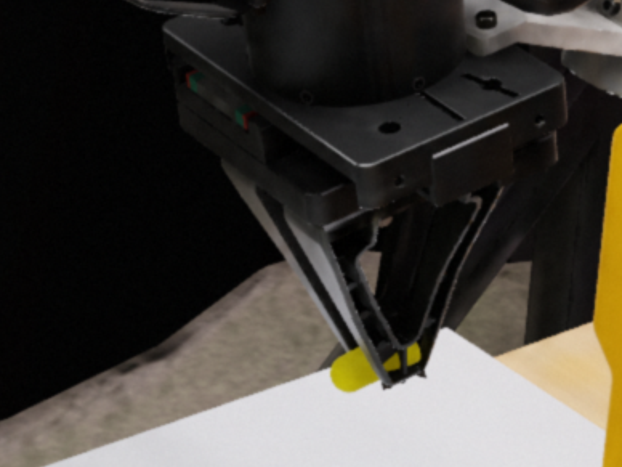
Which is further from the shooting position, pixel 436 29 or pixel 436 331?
pixel 436 331

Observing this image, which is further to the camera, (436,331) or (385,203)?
(436,331)

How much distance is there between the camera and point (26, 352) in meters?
2.307

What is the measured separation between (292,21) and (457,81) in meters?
0.046

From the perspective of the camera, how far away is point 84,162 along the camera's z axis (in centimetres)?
227.2

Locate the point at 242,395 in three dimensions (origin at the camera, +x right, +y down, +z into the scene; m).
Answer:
(-0.048, 0.113, 2.403)

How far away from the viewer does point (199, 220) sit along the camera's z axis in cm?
241.1

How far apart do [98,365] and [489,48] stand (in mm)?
1509

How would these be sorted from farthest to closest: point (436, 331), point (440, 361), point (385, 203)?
point (440, 361) > point (436, 331) > point (385, 203)

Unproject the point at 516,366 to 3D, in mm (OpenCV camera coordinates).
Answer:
(74, 48, 1236)

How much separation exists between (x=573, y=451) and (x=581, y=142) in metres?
1.007

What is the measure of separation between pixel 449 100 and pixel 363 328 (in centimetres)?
8.1

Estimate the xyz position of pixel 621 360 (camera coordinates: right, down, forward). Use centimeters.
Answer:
(7.0, 2.9, 77.7)

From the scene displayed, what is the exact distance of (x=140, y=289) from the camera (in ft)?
7.792

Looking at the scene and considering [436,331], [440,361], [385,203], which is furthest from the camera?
[440,361]

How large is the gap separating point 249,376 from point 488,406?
1263 millimetres

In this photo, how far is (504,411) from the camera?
1.166 metres

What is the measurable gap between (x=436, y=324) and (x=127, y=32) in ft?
4.384

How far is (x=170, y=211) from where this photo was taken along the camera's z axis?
236.9 cm

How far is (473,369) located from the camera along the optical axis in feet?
3.905

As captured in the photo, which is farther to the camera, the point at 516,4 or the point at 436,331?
the point at 436,331

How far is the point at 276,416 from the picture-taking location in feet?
3.792

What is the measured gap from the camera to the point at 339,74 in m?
0.864
